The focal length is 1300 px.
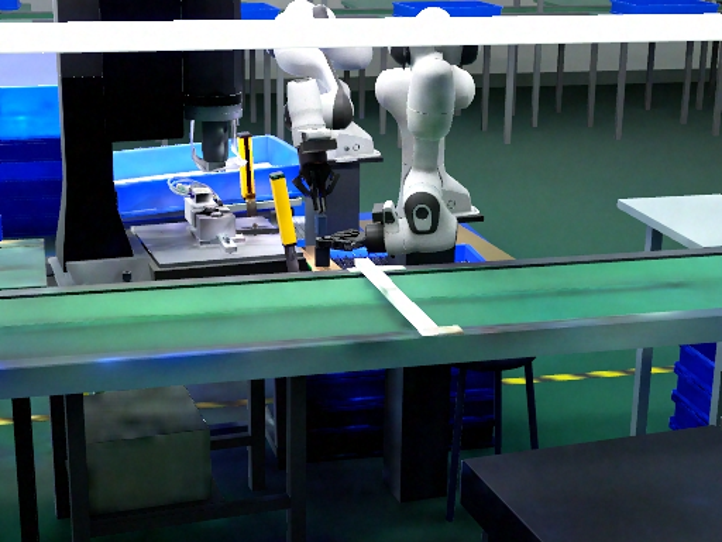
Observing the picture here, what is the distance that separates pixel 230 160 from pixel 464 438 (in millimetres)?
1244

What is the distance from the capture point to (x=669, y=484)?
8.147 feet

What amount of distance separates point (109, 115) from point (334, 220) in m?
1.269

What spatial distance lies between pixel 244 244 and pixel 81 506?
0.734 metres

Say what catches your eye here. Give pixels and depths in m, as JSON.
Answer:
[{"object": "metal fixture block", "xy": [227, 225], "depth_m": 3.198}, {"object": "yellow light curtain", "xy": [282, 212], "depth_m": 3.046}]

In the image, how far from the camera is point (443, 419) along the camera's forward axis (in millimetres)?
3591

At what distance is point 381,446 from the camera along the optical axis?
391.0cm

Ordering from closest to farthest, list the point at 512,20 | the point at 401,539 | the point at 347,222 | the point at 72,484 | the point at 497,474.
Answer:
the point at 497,474 → the point at 512,20 → the point at 72,484 → the point at 401,539 → the point at 347,222

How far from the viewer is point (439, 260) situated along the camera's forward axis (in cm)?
344.8

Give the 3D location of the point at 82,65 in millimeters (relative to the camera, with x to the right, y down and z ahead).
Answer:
(-633, -467, 2963)

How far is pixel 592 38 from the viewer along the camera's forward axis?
8.447 feet

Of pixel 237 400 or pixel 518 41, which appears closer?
pixel 518 41

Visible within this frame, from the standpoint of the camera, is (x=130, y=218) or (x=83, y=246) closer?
(x=83, y=246)

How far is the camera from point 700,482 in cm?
249.7

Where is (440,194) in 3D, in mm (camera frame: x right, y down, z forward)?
(194, -188, 3180)

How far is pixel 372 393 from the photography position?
3.850m

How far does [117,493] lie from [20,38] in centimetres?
121.7

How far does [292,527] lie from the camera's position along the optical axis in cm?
329.7
